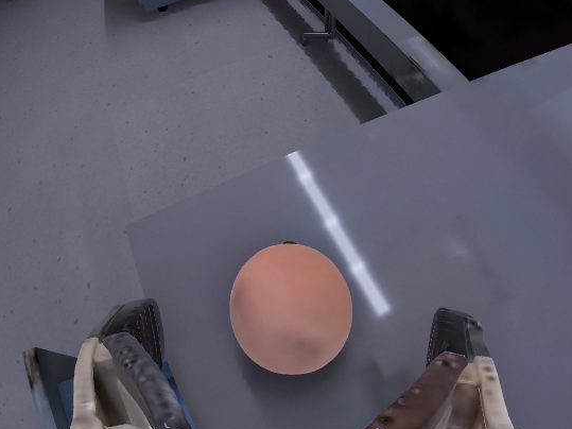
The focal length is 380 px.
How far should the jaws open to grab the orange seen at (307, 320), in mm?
50 millimetres or so.
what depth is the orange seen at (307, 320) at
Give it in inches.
5.3 inches.
